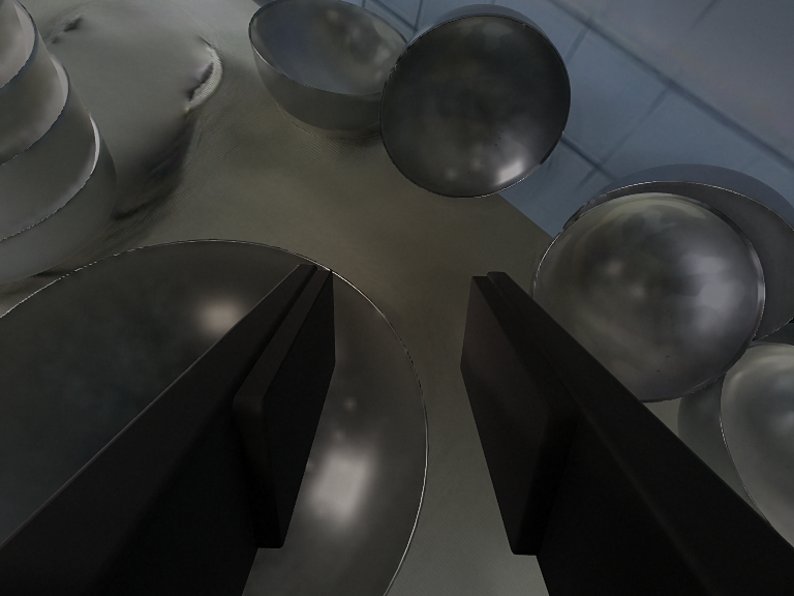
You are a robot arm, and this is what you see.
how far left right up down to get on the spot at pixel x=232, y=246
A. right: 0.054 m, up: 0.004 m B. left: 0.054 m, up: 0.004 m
B

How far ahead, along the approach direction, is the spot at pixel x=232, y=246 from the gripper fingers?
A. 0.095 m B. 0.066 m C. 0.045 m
C

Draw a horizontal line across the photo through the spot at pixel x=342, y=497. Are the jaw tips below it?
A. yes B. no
B

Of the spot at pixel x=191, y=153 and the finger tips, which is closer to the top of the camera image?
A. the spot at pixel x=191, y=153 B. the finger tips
A

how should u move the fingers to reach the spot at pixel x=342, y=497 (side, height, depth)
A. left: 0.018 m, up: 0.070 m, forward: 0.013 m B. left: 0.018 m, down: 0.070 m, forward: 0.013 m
B

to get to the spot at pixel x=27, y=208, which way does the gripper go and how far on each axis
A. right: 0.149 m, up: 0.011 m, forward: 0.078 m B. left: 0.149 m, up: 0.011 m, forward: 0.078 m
B

